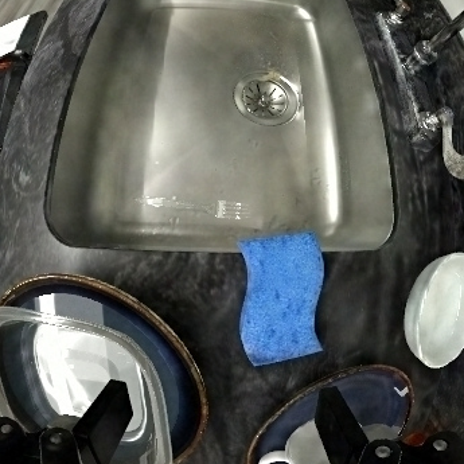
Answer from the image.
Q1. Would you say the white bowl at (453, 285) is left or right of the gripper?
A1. right

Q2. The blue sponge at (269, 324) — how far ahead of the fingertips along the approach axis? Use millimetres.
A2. about 110 mm

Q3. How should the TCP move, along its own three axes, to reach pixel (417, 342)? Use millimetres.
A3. right by 190 mm, down by 47 mm, forward by 99 mm

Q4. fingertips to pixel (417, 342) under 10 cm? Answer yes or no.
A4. no

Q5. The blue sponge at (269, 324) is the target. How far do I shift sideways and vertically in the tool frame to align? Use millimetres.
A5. right by 35 mm, down by 11 mm

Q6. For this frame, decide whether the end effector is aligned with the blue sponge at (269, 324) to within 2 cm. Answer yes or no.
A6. no

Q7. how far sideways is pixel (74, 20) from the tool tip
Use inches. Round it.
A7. left by 9 in

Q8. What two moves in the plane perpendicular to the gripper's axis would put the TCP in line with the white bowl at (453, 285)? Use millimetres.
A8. right by 295 mm, down by 11 mm

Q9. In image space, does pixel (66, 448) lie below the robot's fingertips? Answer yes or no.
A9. yes

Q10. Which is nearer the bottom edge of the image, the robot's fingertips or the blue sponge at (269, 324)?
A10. the robot's fingertips

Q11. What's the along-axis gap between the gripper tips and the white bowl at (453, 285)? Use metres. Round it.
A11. about 0.15 m

